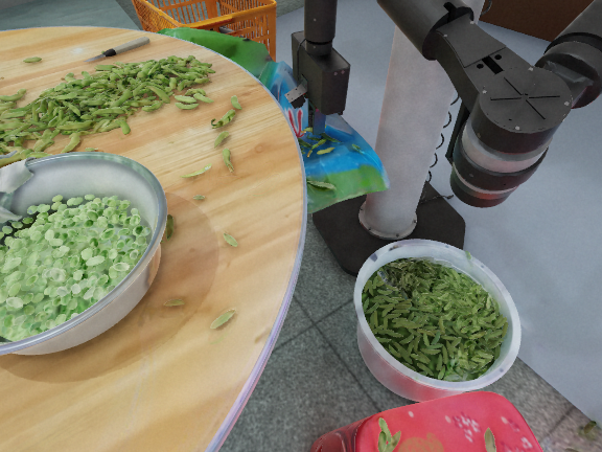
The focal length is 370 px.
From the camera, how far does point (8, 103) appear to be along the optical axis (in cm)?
64.5

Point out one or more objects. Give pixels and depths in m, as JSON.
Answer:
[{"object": "green bean pods", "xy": [385, 430], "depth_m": 0.566}, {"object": "white tub", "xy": [381, 370], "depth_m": 0.964}]

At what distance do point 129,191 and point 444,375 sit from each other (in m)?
0.810

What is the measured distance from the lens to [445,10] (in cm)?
36.4

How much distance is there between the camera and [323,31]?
1.766ft

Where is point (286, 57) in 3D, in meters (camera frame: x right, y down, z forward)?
(-0.091, -1.067, 2.317)

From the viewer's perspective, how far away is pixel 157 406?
13.06 inches

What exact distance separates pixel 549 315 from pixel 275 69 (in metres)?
1.112

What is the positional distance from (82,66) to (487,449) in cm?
100.3

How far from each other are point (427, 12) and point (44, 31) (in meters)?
0.918

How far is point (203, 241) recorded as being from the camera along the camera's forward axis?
0.452 m

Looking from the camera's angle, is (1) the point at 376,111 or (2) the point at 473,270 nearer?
(2) the point at 473,270

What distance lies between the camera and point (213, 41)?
40.75 inches

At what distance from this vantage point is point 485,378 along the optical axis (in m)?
0.833

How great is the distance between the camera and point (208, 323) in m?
0.382

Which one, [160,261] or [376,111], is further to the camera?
[376,111]

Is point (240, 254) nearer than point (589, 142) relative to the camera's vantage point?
Yes

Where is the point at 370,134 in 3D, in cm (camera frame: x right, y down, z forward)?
(33.7, -44.5, 178.9)
